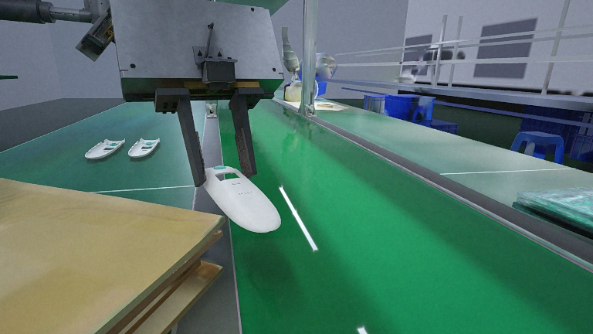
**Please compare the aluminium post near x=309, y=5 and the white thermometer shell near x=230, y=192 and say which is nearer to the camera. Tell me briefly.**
The white thermometer shell is closer.

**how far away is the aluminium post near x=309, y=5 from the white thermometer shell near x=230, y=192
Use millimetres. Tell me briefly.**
955 mm

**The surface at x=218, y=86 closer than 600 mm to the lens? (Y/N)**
Y

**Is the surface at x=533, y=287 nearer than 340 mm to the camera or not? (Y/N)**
Y

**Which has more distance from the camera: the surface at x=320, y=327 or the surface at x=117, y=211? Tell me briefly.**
Farther: the surface at x=117, y=211

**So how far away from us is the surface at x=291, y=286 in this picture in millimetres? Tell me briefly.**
239 mm from the camera.

